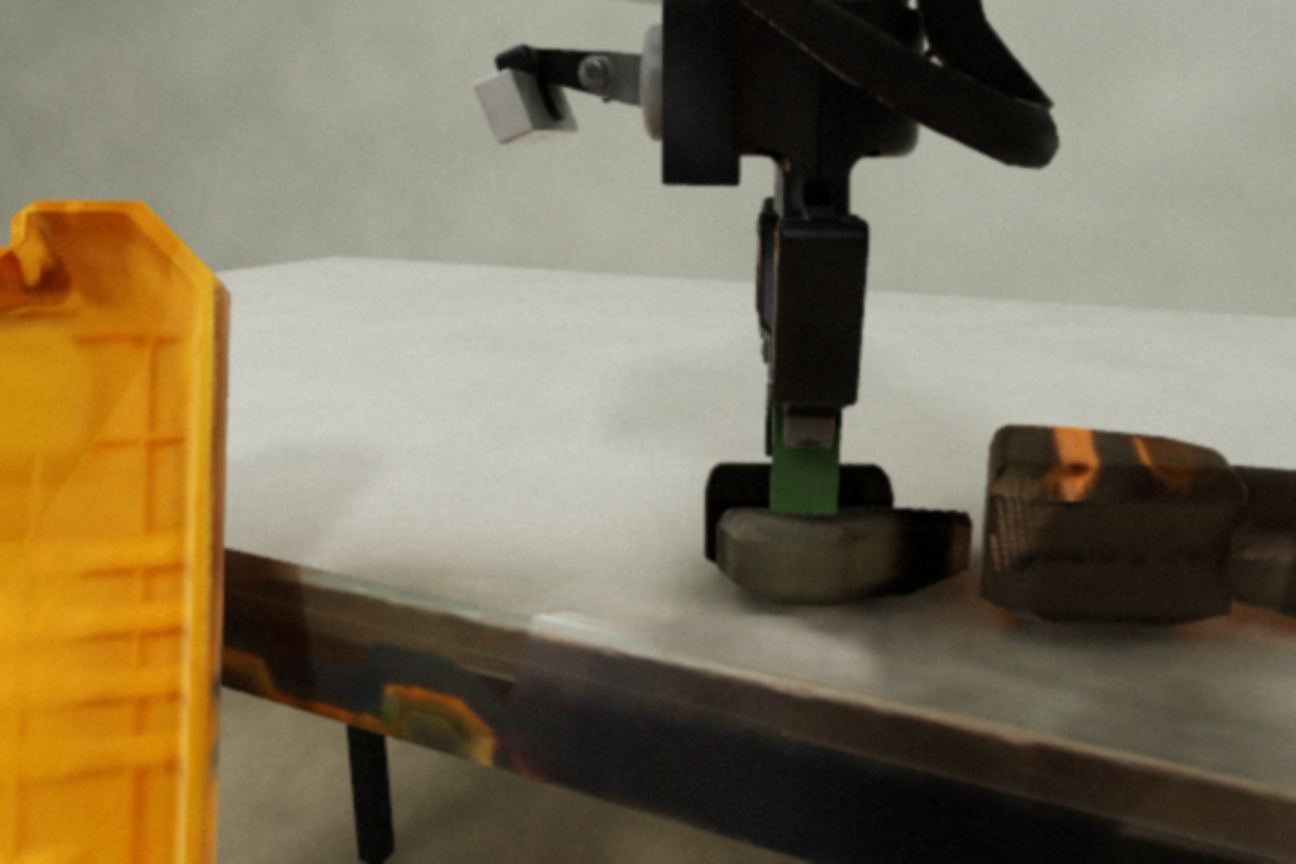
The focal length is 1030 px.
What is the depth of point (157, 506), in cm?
38.8
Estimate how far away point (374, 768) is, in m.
1.726
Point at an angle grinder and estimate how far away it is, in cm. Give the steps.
Pixel: (1276, 531)
Edge pixels: (1194, 621), (1207, 447)
Apparent size = sqrt((1207 - 1194)^2 + (621 - 447)^2) = 174 px
Real size: about 6.2 cm
Distance from the camera = focal length * real size / apparent size = 1030 * 6.2 / 174 = 36.7 cm
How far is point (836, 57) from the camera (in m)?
0.258
